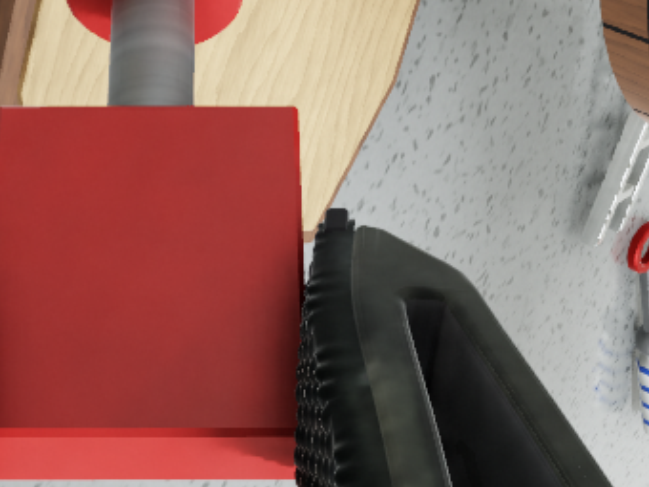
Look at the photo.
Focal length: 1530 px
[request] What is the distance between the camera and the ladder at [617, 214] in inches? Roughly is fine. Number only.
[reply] 20
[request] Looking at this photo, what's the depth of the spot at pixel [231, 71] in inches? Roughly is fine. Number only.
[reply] 11
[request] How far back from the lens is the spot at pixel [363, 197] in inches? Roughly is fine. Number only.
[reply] 15
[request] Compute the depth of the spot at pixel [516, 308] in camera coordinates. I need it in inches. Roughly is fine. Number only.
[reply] 19
